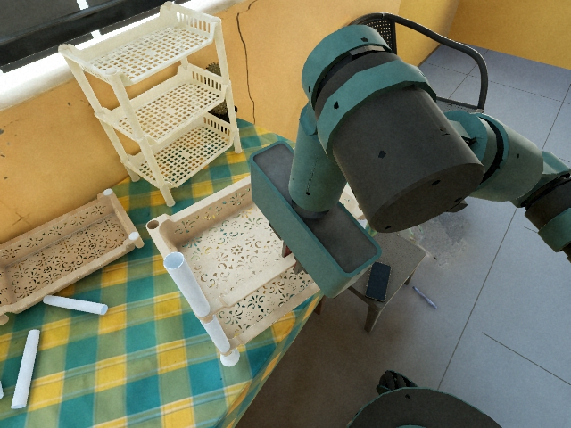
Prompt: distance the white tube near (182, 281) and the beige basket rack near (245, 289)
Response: Approx. 11.3cm.

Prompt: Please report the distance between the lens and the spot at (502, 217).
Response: Approx. 151.7cm.

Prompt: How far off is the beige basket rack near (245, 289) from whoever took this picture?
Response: Approx. 39.7cm.

